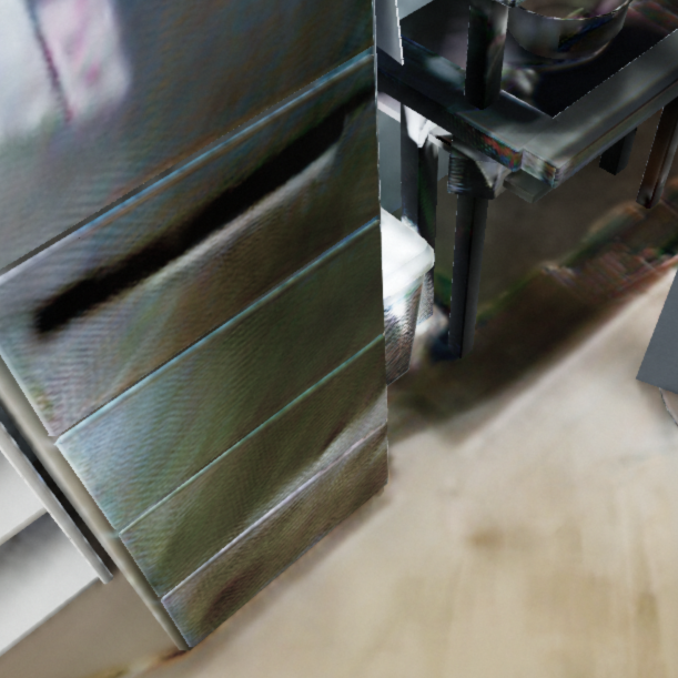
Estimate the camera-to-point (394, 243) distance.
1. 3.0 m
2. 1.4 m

2

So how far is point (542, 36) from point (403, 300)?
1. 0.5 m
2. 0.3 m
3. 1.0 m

1

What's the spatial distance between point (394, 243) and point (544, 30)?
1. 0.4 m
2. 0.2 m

1

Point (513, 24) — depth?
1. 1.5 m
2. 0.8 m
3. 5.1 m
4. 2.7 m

1

